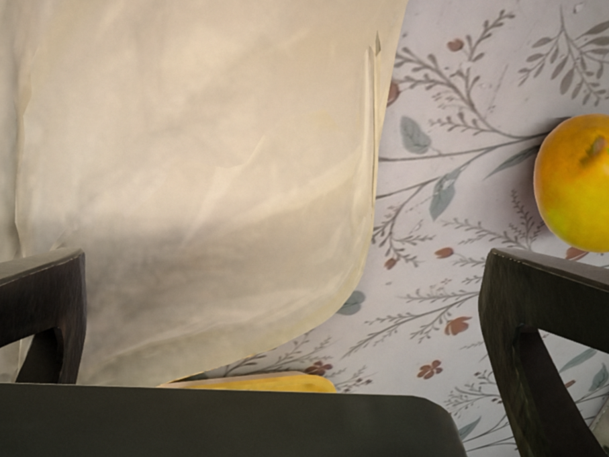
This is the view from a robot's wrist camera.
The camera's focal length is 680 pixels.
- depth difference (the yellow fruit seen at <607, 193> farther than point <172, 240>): 34 mm
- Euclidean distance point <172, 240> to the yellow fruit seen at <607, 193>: 161 mm
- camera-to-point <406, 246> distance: 328 mm
